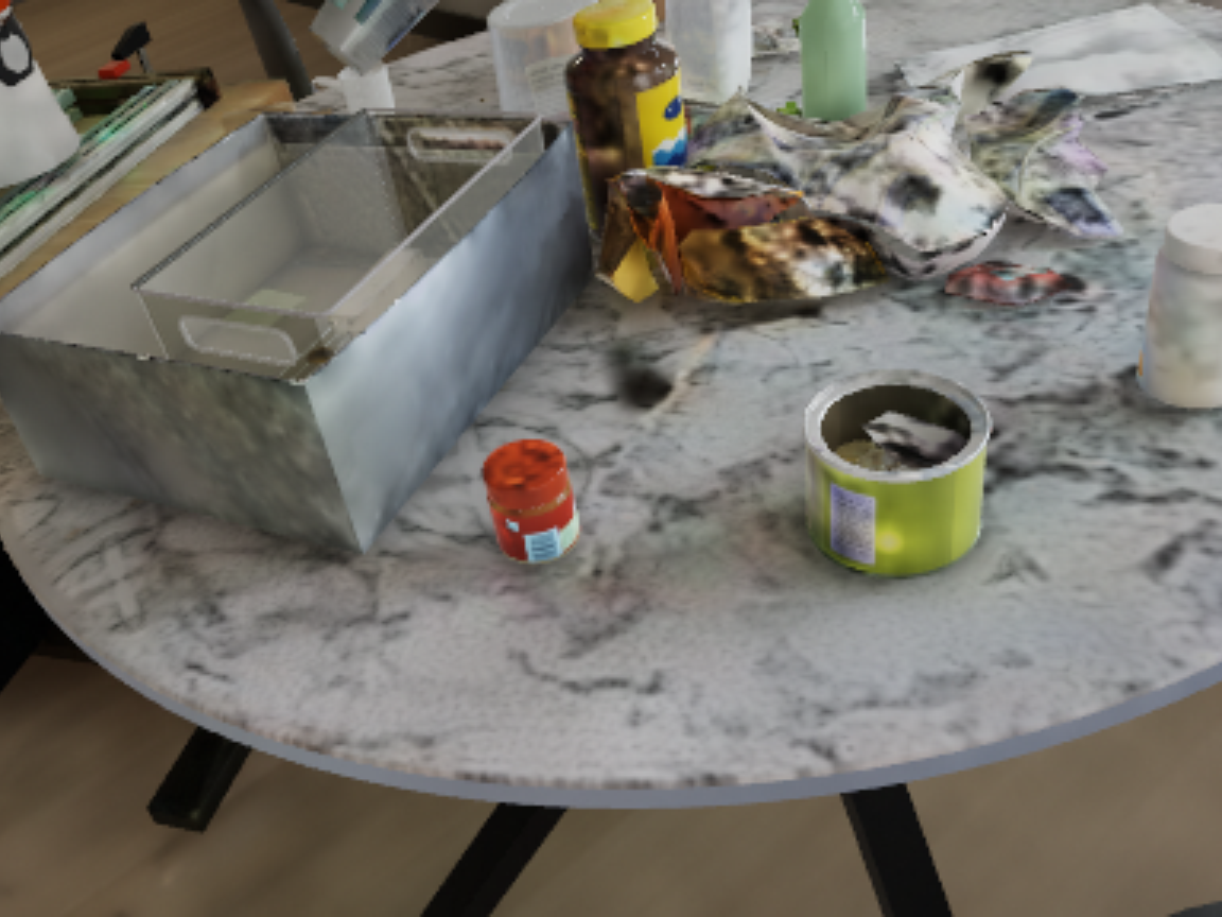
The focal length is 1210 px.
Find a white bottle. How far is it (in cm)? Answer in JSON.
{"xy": [1191, 342], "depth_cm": 60.7}
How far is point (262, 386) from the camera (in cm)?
61.7
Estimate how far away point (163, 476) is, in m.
0.722
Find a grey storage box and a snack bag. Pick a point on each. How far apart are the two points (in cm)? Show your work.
Grey storage box: at (434, 386), depth ≈ 69.9 cm
Snack bag: at (685, 224), depth ≈ 80.5 cm
Gap in the image plane ≈ 19.9 cm
Depth gap = 80.5 - 69.9 = 10.6 cm
Straight-line distance = sqrt(gap in the image plane^2 + depth gap^2) = sqrt(19.9^2 + 10.6^2) = 22.5 cm
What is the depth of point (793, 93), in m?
1.045
